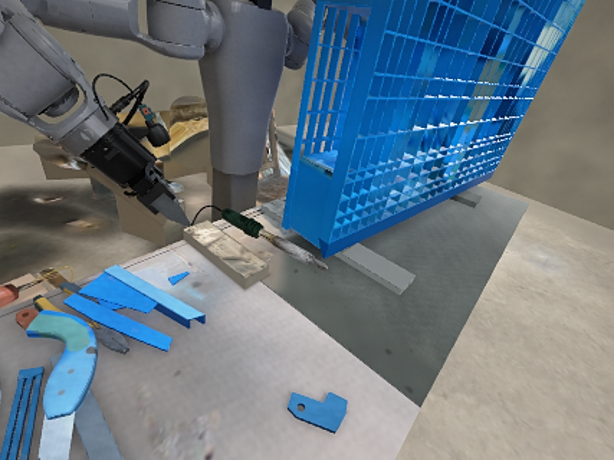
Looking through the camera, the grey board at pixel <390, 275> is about 0.71 metres away.
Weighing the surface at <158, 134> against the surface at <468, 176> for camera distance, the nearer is the surface at <158, 134>.
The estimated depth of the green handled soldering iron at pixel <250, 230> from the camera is 0.75 metres.
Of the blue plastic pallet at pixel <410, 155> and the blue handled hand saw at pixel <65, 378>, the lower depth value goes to the blue handled hand saw.
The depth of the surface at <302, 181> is 0.70 metres.
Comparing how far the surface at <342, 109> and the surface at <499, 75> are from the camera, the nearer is the surface at <342, 109>.
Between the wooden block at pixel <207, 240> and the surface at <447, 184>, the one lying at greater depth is the surface at <447, 184>.
